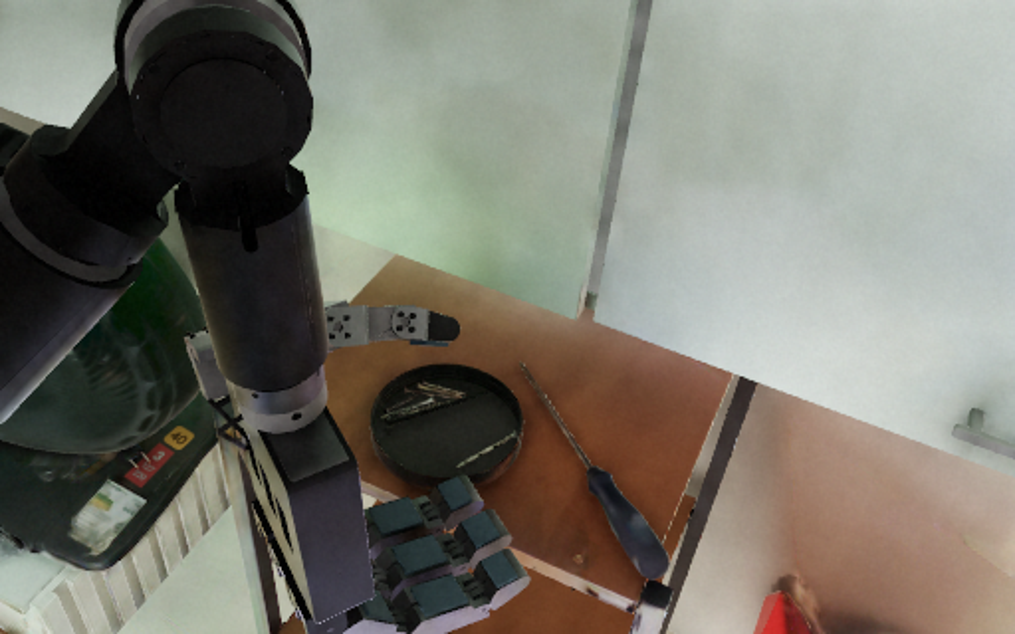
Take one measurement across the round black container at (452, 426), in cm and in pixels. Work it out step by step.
Real size ~ 12.2 cm
Endpoints: (371, 426), (522, 426)
Apparent size = 522 - 371 = 151 px
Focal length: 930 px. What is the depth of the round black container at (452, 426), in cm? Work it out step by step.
Depth = focal length * real size / apparent size = 930 * 12.2 / 151 = 75.1 cm
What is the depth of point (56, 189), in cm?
35.4
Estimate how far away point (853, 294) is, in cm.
57.1
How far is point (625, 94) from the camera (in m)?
0.57
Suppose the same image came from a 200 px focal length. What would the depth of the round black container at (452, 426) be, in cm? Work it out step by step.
Depth = focal length * real size / apparent size = 200 * 12.2 / 151 = 16.2 cm
